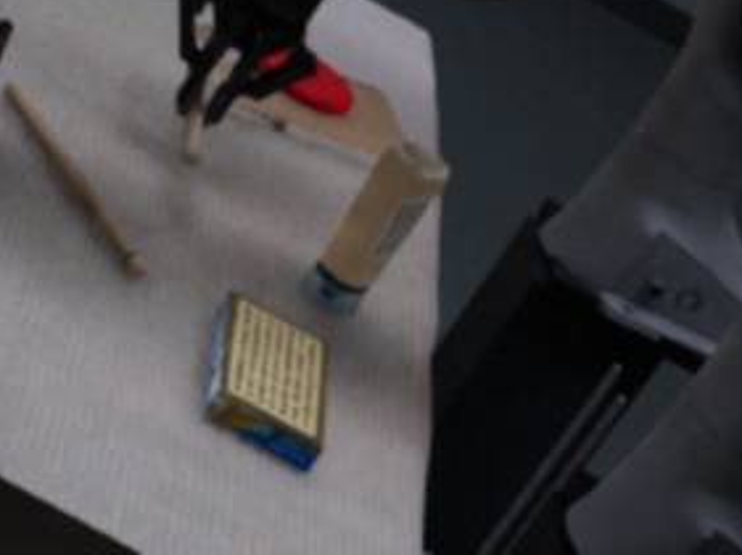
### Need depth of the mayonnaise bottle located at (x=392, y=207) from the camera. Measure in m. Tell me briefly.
About 2.1 metres from the camera.

